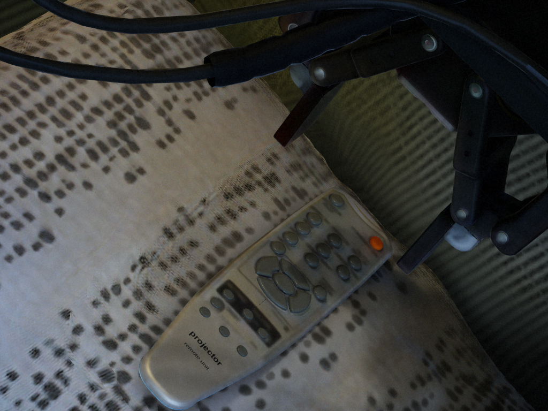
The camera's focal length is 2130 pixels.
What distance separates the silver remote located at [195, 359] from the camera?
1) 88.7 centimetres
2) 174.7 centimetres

1

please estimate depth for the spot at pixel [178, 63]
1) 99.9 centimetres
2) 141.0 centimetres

1

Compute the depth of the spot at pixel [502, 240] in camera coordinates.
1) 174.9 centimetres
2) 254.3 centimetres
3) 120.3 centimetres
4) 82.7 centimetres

4

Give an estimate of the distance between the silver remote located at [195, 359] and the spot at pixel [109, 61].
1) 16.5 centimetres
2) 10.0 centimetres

1

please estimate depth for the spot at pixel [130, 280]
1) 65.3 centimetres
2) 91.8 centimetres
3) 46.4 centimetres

2

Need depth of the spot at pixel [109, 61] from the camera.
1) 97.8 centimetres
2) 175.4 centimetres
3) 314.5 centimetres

1

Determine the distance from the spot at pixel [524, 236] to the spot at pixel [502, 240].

1.0 centimetres.

